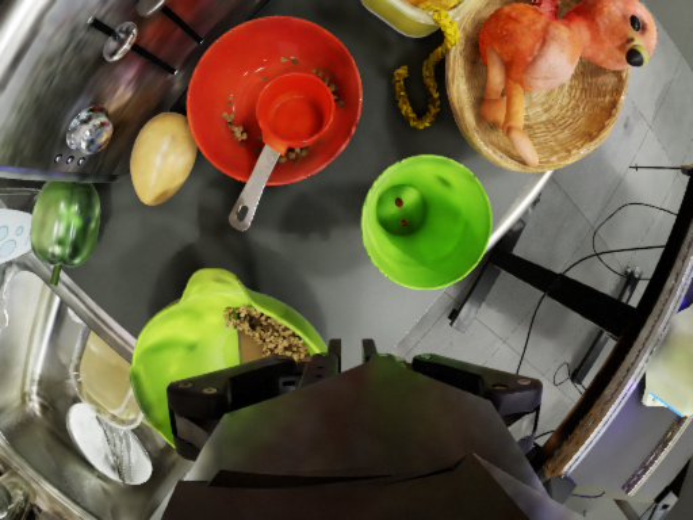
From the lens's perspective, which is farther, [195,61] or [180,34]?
[195,61]

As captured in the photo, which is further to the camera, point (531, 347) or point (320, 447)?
point (531, 347)

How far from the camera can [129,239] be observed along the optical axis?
1.063 feet

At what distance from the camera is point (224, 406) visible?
0.325ft

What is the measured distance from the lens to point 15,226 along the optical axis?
252mm

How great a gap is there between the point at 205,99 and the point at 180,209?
0.372ft

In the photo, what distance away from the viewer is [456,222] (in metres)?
0.262

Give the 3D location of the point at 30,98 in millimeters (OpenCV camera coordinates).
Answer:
(-194, -99, 137)

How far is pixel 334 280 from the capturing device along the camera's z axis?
13.23 inches

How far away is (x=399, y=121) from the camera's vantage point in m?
0.304

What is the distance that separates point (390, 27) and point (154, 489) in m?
0.860

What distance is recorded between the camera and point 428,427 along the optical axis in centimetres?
3.9

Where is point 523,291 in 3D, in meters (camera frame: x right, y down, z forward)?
(0.686, 0.123, 1.243)

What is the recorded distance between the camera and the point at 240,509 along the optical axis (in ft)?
0.088

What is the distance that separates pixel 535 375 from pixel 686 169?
1.189 meters

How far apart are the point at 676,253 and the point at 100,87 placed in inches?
26.66

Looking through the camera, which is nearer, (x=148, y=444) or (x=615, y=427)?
(x=615, y=427)

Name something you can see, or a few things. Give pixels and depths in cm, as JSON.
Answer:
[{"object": "green cup", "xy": [458, 243], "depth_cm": 25.3}, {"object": "red measuring scoop", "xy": [282, 111], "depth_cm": 28.3}, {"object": "green vegetable", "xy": [57, 230], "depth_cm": 24.9}, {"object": "bird toy", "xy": [615, 26], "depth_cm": 17.6}, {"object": "yellow knitted strip", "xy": [397, 81], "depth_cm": 28.7}, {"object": "plastic tub", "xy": [406, 23], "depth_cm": 25.0}]
